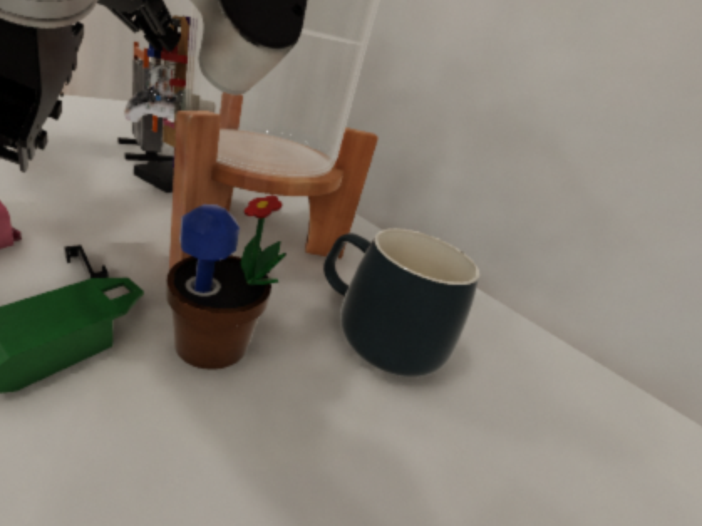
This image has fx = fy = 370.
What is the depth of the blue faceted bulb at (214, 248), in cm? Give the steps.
Real span ≈ 3.1 cm
Opposite edges: (180, 248), (236, 248)
Apparent span = 236 - 180 = 56 px
Distance from the camera = focal length × real span / apparent span = 370 × 3.1 / 56 = 20.5 cm
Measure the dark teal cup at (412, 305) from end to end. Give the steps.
Real span ≈ 12.1 cm
Opposite edges: (325, 276), (465, 323)
Apparent span = √((465 - 325)² + (323 - 276)²) = 148 px
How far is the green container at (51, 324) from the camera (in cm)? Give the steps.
Real span ≈ 5.1 cm
Opposite edges: (41, 293), (75, 365)
Apparent span = √((75 - 41)² + (365 - 293)²) = 80 px
Distance from the camera = focal length × real span / apparent span = 370 × 5.1 / 80 = 23.6 cm
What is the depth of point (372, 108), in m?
0.531
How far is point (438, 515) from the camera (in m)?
0.193
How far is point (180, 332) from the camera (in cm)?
23.3
